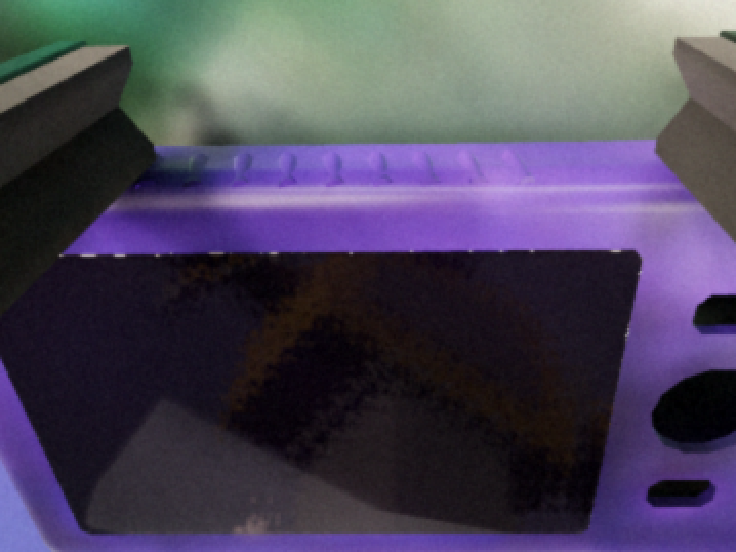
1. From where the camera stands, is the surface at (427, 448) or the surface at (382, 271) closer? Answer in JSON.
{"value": "surface at (382, 271)"}
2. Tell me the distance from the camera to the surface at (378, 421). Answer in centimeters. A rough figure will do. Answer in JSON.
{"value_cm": 14}
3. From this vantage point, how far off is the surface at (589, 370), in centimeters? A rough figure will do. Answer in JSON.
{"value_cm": 12}
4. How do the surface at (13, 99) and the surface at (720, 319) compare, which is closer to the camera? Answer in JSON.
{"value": "surface at (13, 99)"}
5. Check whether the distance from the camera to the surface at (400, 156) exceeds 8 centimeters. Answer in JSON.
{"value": true}
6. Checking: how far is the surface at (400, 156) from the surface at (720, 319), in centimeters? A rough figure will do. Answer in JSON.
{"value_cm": 9}
